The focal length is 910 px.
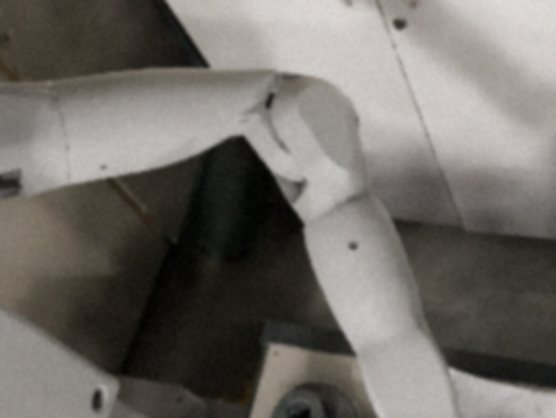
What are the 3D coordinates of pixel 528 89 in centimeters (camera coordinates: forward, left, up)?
(151.7, -42.9, 20.4)

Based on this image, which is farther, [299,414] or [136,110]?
[299,414]

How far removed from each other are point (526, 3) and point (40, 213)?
41.80 inches

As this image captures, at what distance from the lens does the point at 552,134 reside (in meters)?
1.624

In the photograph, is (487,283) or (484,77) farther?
(487,283)

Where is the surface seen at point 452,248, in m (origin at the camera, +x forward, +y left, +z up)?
(2.177, -0.421, -0.095)

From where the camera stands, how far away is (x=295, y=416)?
4.233 ft

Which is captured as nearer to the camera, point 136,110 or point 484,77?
point 136,110

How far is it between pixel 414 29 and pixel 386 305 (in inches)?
24.41

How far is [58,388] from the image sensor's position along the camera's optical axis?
997 millimetres

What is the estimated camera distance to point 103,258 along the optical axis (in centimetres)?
210.5

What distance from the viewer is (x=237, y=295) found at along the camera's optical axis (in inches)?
90.28

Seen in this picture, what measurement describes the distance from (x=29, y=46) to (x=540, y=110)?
37.64 inches

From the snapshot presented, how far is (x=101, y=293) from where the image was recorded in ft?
6.953

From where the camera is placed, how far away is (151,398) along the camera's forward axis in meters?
1.817

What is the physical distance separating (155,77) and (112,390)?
37.1 cm

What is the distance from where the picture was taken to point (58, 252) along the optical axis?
1953mm
